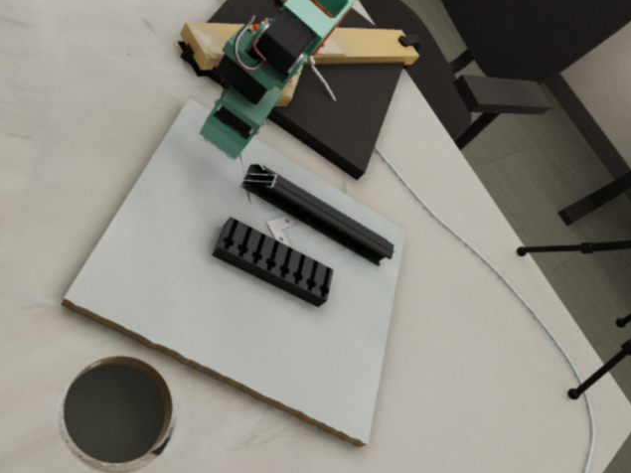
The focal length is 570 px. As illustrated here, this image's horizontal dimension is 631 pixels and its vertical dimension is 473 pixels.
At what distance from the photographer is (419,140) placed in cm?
81.6

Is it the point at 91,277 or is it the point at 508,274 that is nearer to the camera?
the point at 91,277

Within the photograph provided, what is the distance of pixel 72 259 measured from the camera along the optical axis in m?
0.473

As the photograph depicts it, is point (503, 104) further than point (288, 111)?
Yes

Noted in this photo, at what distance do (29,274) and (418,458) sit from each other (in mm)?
389

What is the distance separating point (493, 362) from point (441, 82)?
97.7 centimetres

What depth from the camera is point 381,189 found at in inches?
28.36

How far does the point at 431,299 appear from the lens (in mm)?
672

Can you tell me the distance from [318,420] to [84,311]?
0.711 feet

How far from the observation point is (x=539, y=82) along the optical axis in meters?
1.352

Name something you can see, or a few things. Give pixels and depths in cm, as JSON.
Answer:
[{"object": "black holder", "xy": [236, 240], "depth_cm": 52.7}, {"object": "black metal profile rail", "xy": [347, 228], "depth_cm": 59.5}]

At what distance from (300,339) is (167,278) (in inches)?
5.29

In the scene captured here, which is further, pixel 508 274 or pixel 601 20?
pixel 601 20

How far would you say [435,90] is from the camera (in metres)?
1.444

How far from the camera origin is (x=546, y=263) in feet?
7.243

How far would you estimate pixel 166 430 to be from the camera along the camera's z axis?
0.447m

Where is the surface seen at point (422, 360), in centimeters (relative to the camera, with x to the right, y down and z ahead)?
(11.6, 13.4, 61.9)

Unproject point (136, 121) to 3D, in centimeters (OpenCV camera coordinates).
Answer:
(-17.9, -11.5, 57.4)
